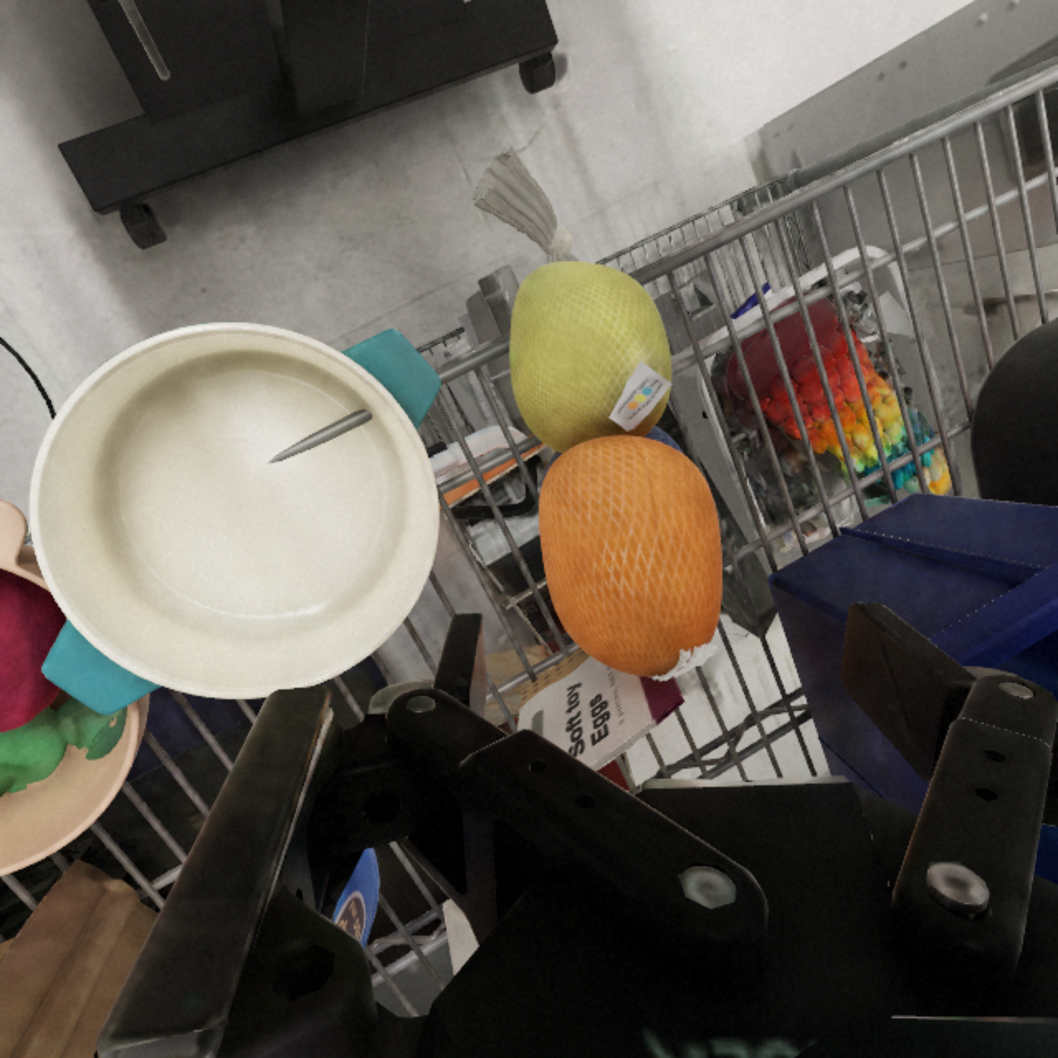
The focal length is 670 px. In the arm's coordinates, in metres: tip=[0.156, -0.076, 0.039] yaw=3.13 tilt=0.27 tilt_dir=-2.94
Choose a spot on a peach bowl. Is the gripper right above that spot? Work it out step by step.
Peach bowl: at (55, 805)
Going straight down, the gripper lands at: (600, 580)
Gap right in the picture ≈ -0.191 m
Gap up in the picture ≈ -0.093 m
Picture right, in the arm's axes = (cos(yaw), sin(yaw)) = (cos(3.13), sin(3.13)) = (-1.000, 0.012)
Picture up, in the arm's axes = (-sin(yaw), cos(yaw)) = (-0.012, -1.000)
Move = gap right × picture right + gap up × picture up = -0.191 × (-1.000, 0.012) + (-0.093) × (-0.012, -1.000) = (0.192, 0.091) m
Target = tip + move = (0.156, -0.076) + (0.192, 0.091) = (0.348, 0.015) m
Length of the move = √(0.192² + 0.091²) = 0.212 m
Lined up (within 0.02 m)? 0.212 ≥ 0.02, so no
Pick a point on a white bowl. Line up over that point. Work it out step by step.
White bowl: at (161, 572)
Going straight down, the gripper lands at: (600, 580)
Gap right in the picture ≈ -0.148 m
Gap up in the picture ≈ -0.011 m
Picture right, in the arm's axes = (cos(yaw), sin(yaw)) = (cos(3.13), sin(3.13)) = (-1.000, 0.012)
Picture up, in the arm's axes = (-sin(yaw), cos(yaw)) = (-0.012, -1.000)
Move = gap right × picture right + gap up × picture up = -0.148 × (-1.000, 0.012) + (-0.011) × (-0.012, -1.000) = (0.148, 0.009) m
Target = tip + move = (0.156, -0.076) + (0.148, 0.009) = (0.304, -0.067) m
Length of the move = √(0.148² + 0.009²) = 0.148 m
Already lined up (within 0.02 m)? 0.148 ≥ 0.02, so no
